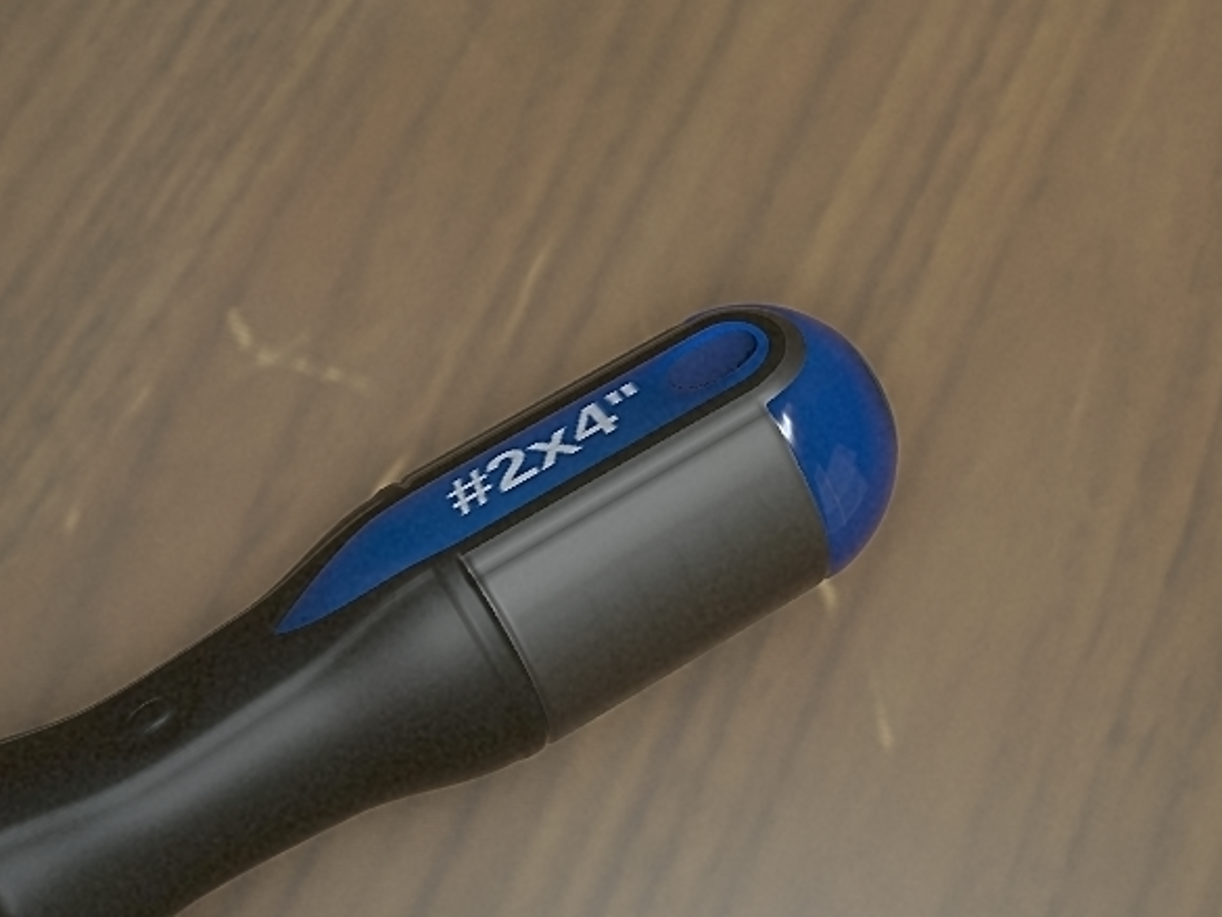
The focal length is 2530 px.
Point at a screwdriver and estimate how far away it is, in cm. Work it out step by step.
Position in the image: (776, 435)
Opposite edges: (319, 539), (463, 781)
Apparent size = √((463 - 319)² + (781 - 539)²) = 282 px
True size ≈ 3.0 cm
Depth = focal length × true size / apparent size = 2530 × 3.0 / 282 = 26.9 cm
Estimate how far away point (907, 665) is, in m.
0.30
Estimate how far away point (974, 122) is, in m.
0.33
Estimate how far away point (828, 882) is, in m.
0.29
